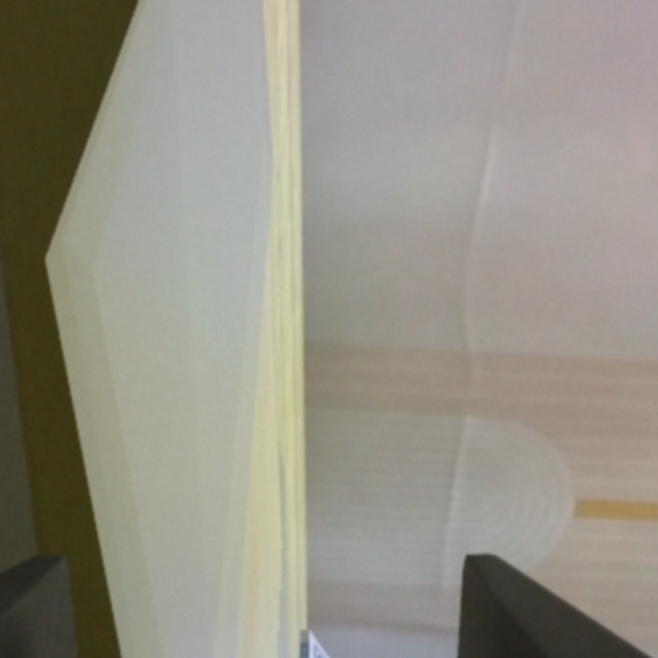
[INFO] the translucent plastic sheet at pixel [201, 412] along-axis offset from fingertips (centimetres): 3.6
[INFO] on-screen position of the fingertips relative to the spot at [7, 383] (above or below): below
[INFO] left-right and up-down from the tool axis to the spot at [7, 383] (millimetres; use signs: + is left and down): [+50, +21]
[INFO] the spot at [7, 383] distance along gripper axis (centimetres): 9.7
